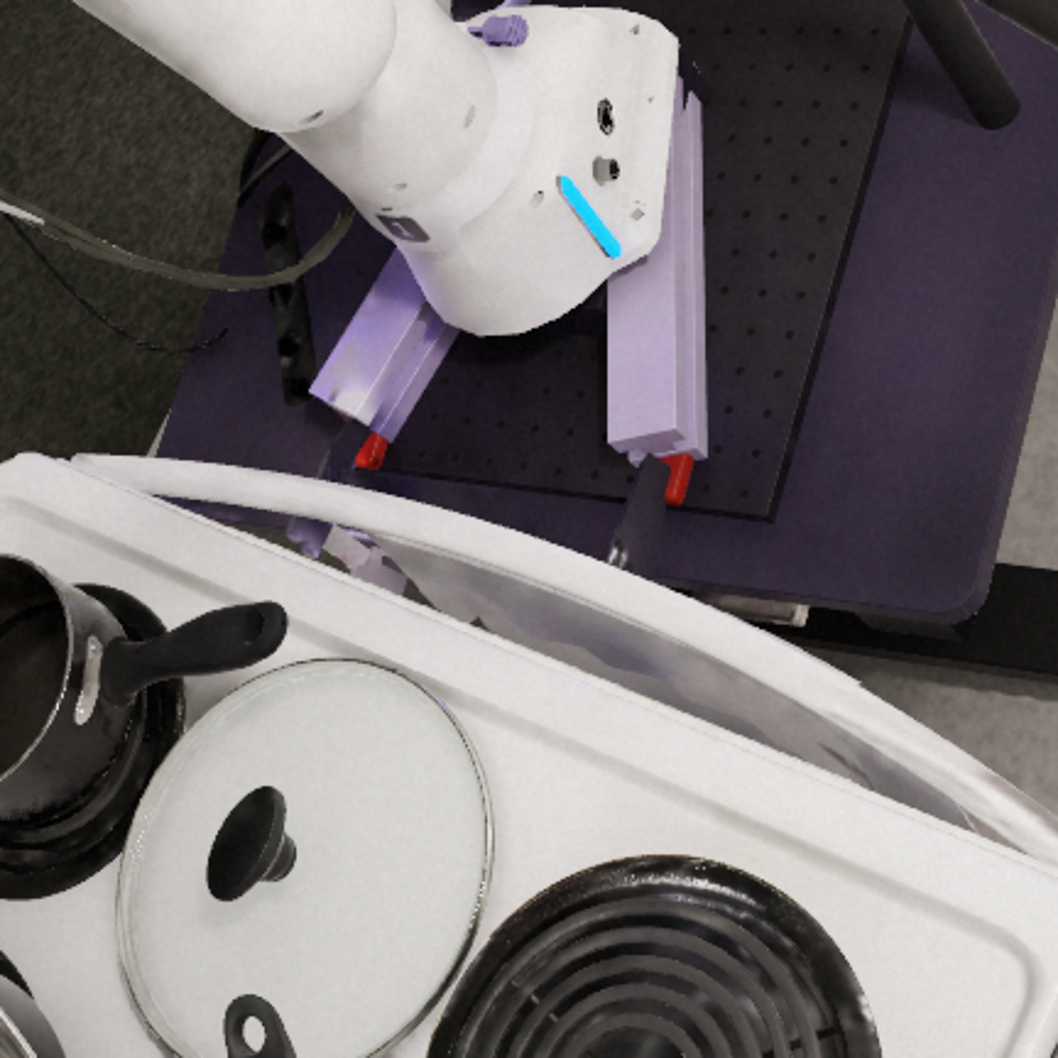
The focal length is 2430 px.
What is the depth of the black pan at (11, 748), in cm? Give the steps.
Actual span ≈ 12.6 cm
Edge pixels: (44, 822), (85, 595)
Span in the image = √((85 - 44)² + (822 - 595)²) = 231 px
Depth = focal length · actual span / span in the image = 2430 · 12.6 / 231 = 132.5 cm
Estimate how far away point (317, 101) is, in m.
1.147
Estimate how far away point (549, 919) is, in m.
1.192
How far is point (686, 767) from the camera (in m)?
1.178
